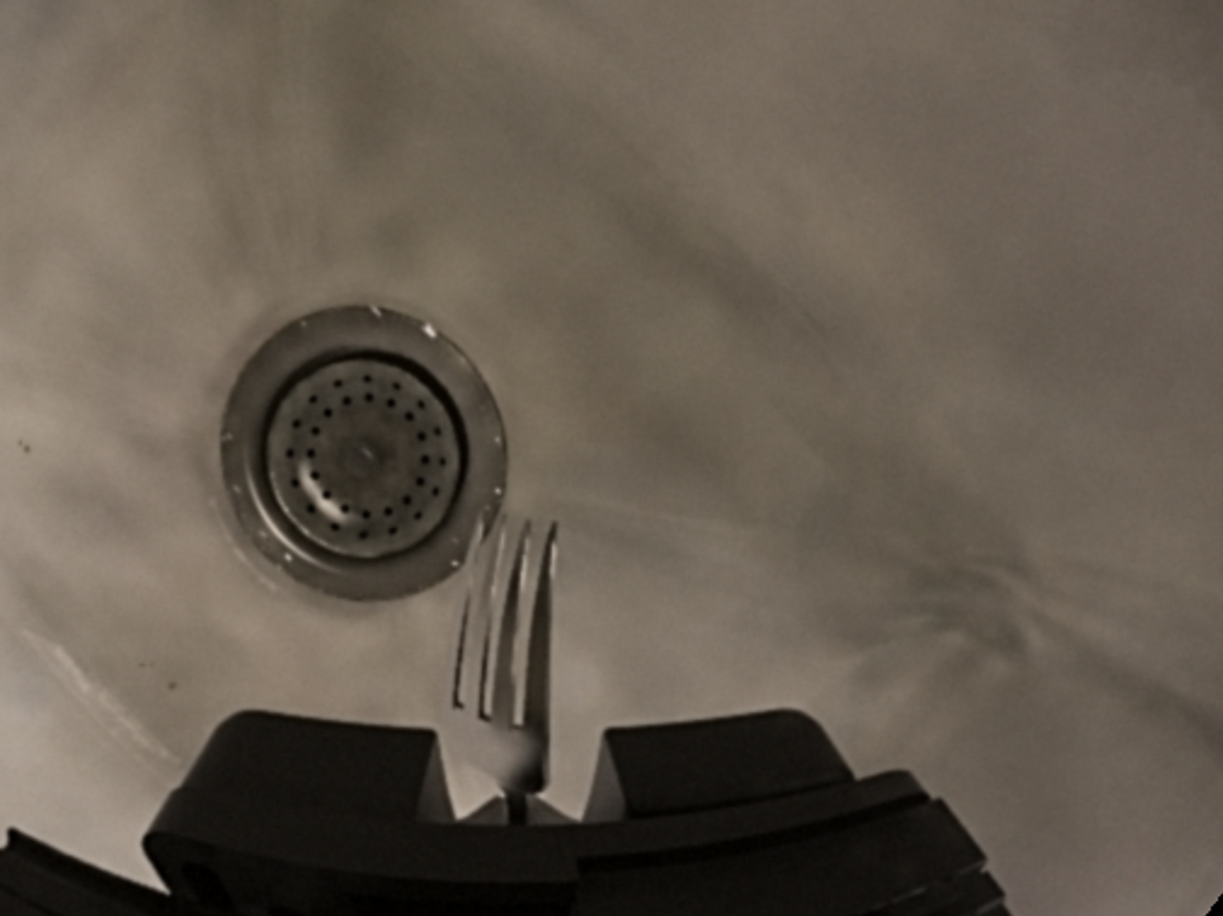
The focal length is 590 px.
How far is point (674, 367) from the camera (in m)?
0.205
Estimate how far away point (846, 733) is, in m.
0.203
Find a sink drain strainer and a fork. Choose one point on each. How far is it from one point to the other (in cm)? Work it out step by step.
Sink drain strainer: pixel (393, 459), depth ≈ 24.3 cm
Fork: pixel (524, 764), depth ≈ 10.9 cm
Difference across the image ≈ 7.6 cm
Depth difference = 24.3 − 10.9 = 13.4 cm
Total distance = √(difference across the image² + depth difference²) = √(7.6² + 13.4²) = 15.4 cm
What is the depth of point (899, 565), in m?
0.211
